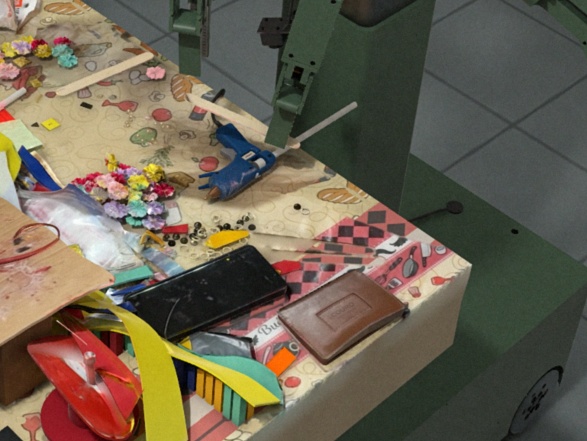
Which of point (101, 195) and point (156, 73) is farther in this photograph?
point (156, 73)

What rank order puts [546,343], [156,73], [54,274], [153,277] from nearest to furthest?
1. [54,274]
2. [153,277]
3. [156,73]
4. [546,343]

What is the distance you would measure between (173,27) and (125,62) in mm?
278

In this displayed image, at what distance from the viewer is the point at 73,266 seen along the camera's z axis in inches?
55.73

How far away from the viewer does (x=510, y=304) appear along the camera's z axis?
2.237 metres

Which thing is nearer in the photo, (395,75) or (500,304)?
(395,75)

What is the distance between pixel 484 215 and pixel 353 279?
85.1 centimetres

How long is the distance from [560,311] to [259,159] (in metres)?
0.761

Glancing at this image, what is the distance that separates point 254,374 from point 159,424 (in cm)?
11.6

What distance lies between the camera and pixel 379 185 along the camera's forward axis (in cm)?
202.6

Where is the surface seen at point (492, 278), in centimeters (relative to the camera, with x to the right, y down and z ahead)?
(30.4, 8.8, 227.4)

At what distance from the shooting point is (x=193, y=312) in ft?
4.940

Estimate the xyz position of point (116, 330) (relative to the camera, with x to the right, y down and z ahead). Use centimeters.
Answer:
(-17.1, 10.6, 144.6)

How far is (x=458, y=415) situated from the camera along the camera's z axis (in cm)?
215.7

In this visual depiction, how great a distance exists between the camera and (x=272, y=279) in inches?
60.91

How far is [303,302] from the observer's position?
5.044 feet

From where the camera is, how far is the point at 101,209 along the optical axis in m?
1.602
